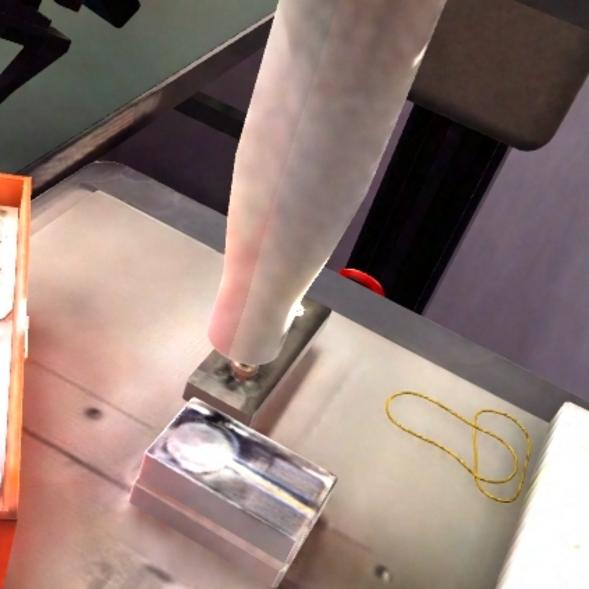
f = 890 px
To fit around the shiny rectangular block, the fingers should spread 7.3 centimeters.
